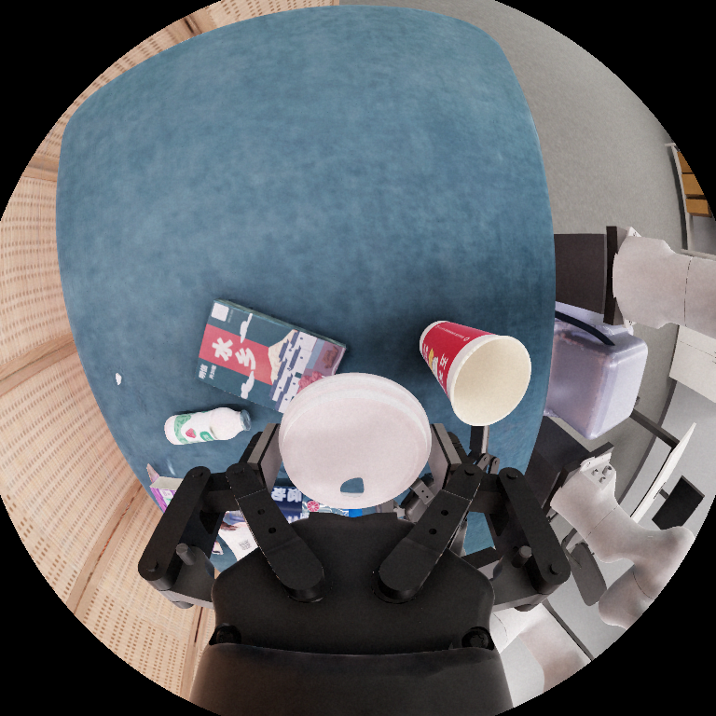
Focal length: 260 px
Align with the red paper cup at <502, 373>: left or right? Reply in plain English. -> Right, judging by the image.
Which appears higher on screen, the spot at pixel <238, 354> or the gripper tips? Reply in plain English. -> The spot at pixel <238, 354> is higher in the image.
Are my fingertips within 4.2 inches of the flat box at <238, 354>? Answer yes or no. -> No.
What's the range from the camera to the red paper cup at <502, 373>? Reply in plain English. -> Around 8.9 inches.
